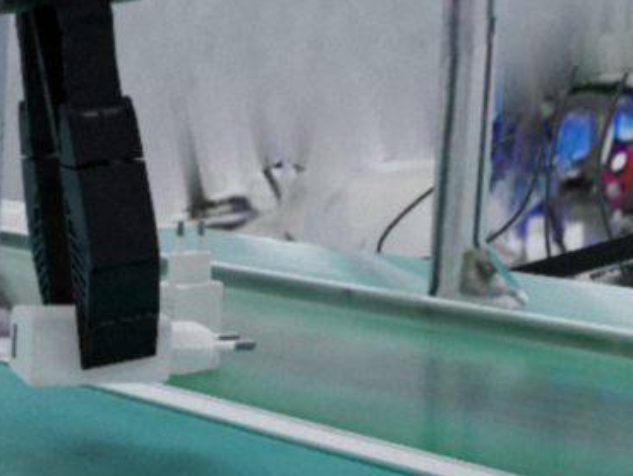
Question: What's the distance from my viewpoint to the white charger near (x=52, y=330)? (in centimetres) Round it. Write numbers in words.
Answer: Fifty-four centimetres

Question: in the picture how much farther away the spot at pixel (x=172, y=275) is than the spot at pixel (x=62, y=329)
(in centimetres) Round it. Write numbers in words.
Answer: Thirty-four centimetres

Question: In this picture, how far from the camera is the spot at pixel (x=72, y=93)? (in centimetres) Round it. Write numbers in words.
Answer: Fifty-one centimetres

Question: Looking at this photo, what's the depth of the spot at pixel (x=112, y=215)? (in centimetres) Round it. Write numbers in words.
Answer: Fifty-one centimetres

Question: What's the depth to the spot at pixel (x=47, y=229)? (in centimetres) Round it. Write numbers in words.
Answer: Fifty-seven centimetres

